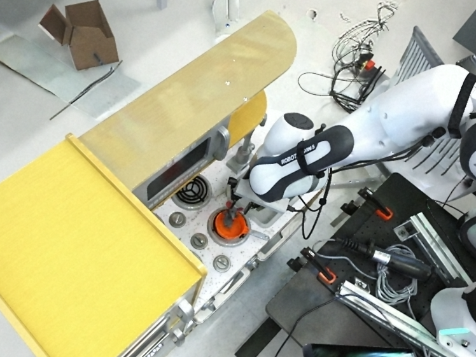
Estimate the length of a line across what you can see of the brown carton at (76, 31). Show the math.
Actual size ≈ 35.2 cm
Edges: (70, 5), (85, 69)
Size in pixels = √((85 - 70)² + (69 - 5)²) = 66 px
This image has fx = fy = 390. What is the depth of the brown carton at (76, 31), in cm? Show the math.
Distance = focal length × actual size / size in pixels = 390 × 35.2 / 66 = 208.0 cm
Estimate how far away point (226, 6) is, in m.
2.450
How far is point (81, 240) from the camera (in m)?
0.689
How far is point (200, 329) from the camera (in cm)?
162.5
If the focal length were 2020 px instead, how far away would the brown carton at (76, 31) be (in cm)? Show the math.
Distance = focal length × actual size / size in pixels = 2020 × 35.2 / 66 = 1077.3 cm
